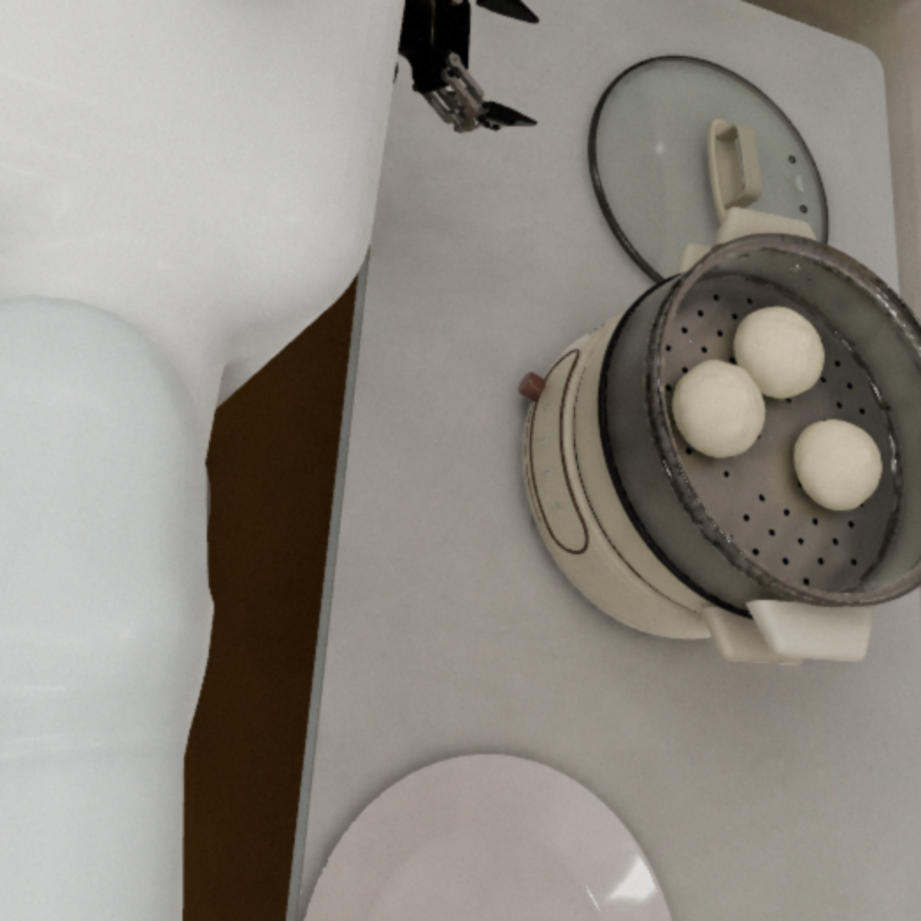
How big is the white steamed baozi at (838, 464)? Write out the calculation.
Physical size ≈ 7.1 cm
Edge pixels: (838, 421), (838, 510)
Size in pixels = 510 - 421 = 89 px
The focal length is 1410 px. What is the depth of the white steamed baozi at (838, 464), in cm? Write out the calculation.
Depth = focal length * physical size / size in pixels = 1410 * 7.1 / 89 = 112.5 cm
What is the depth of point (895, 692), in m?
1.29
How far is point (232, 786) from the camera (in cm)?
175.2
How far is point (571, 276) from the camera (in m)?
1.31
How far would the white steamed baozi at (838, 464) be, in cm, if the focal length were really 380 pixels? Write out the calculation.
Depth = focal length * physical size / size in pixels = 380 * 7.1 / 89 = 30.3 cm
